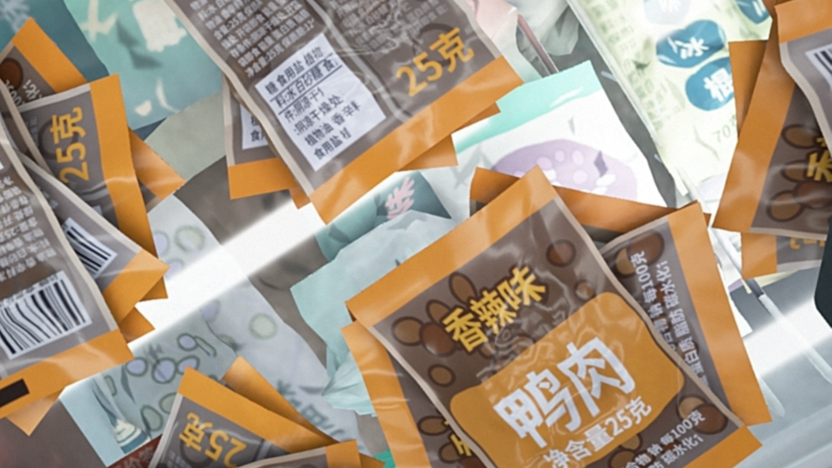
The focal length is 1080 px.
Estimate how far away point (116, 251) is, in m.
0.334
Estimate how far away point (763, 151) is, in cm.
32.2
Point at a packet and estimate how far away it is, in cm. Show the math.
Location: (569, 402)
Endpoints: (465, 444), (639, 305)
Span in the image = √((639 − 465)² + (444 − 305)²) = 223 px
Physical span ≈ 6.8 cm
Depth = focal length × physical span / span in the image = 1080 × 6.8 / 223 = 32.9 cm
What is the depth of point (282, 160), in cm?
32.8
